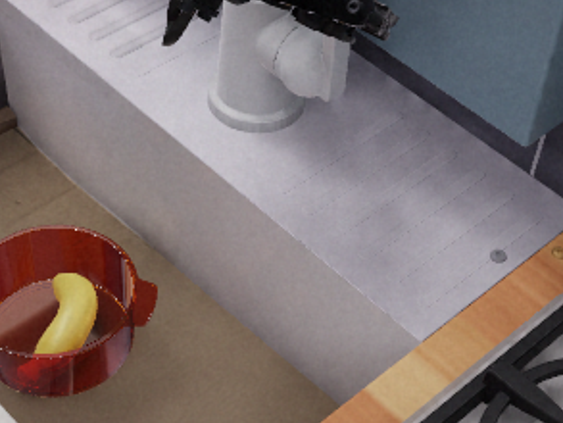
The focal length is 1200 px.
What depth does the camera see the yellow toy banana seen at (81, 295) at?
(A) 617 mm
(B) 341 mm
(A) 617 mm
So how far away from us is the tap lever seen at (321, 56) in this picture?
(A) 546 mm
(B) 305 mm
(A) 546 mm
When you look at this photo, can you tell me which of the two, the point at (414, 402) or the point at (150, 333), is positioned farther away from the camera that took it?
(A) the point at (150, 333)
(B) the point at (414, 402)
(A) the point at (150, 333)
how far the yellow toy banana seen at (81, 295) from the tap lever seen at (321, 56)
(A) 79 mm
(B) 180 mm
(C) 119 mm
(B) 180 mm
